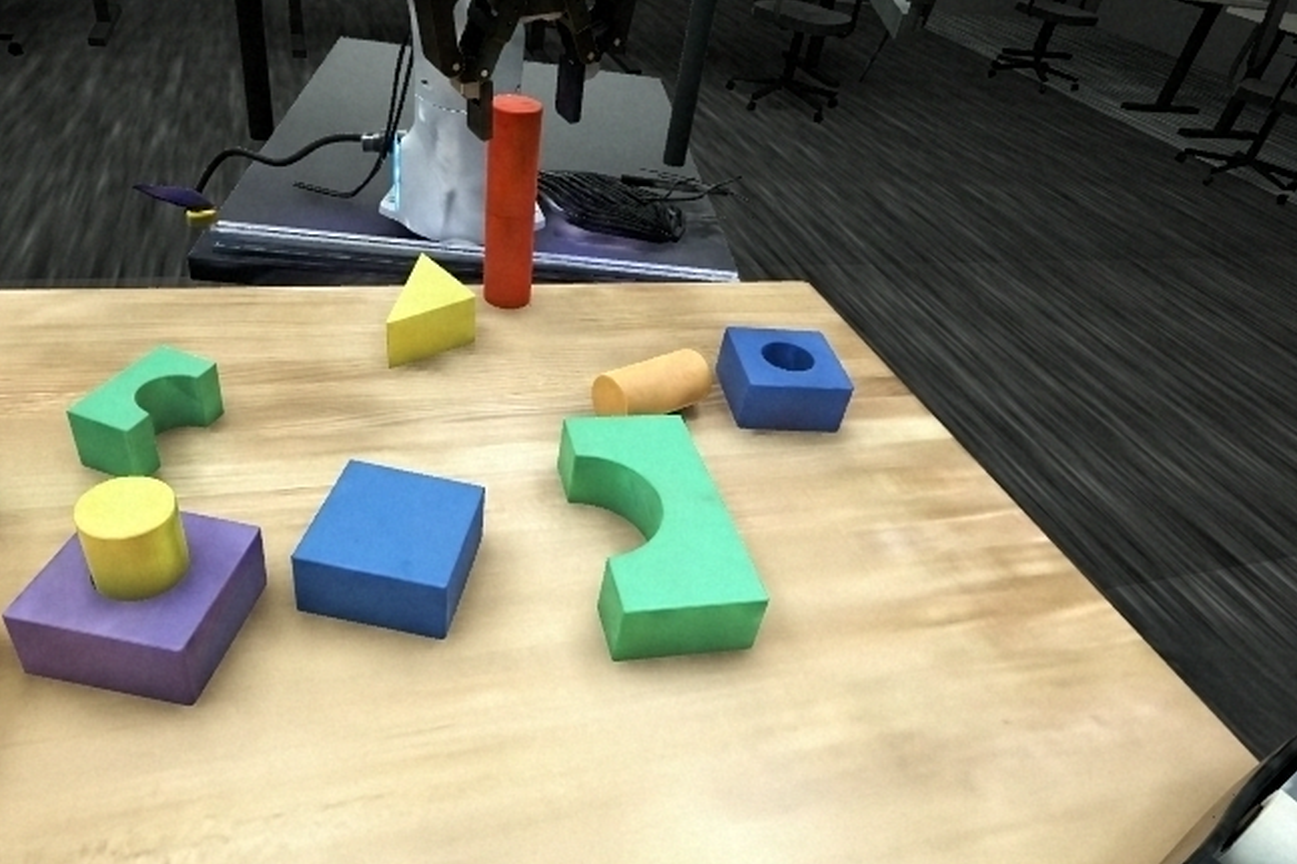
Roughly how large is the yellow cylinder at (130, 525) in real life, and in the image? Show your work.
Actual size ≈ 5.3 cm
Edge pixels: (115, 479), (154, 597)
Size in the image = √((154 − 115)² + (597 − 479)²) = 124 px
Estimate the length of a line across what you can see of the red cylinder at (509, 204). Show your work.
Actual size ≈ 15.6 cm
Edge pixels: (503, 308), (517, 96)
Size in the image = √((517 − 503)² + (308 − 96)²) = 212 px
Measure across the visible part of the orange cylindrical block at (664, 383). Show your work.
Actual size ≈ 8.3 cm
Edge pixels: (593, 406), (709, 370)
Size in the image = √((709 − 593)² + (406 − 370)²) = 121 px
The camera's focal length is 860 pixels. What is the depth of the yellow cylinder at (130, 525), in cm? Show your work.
Distance from the camera = focal length × actual size / size in the image = 860 × 5.3 / 124 = 36.8 cm
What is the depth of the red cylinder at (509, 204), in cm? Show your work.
Distance from the camera = focal length × actual size / size in the image = 860 × 15.6 / 212 = 63.3 cm
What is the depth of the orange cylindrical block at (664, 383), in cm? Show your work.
Distance from the camera = focal length × actual size / size in the image = 860 × 8.3 / 121 = 59.0 cm
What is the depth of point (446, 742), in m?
0.376
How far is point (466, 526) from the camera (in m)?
0.429
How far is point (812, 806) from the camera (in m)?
0.376
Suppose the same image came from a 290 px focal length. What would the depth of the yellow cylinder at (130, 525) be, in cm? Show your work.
Distance from the camera = focal length × actual size / size in the image = 290 × 5.3 / 124 = 12.4 cm
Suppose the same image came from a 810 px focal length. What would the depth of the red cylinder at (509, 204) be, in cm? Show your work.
Distance from the camera = focal length × actual size / size in the image = 810 × 15.6 / 212 = 59.6 cm
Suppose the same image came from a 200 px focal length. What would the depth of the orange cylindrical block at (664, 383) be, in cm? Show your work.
Distance from the camera = focal length × actual size / size in the image = 200 × 8.3 / 121 = 13.7 cm
